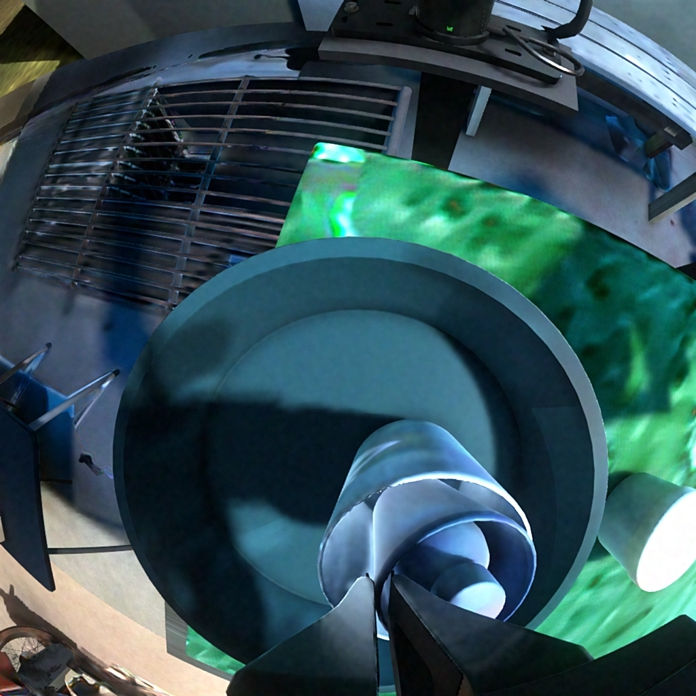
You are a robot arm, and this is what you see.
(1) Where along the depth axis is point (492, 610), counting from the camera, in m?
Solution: 0.076
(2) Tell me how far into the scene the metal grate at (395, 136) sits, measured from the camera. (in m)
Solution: 0.775
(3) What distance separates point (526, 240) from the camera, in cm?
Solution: 20.3
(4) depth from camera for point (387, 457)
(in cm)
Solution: 13.2
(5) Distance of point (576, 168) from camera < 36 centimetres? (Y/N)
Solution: N
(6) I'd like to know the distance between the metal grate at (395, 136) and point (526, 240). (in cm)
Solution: 74.1
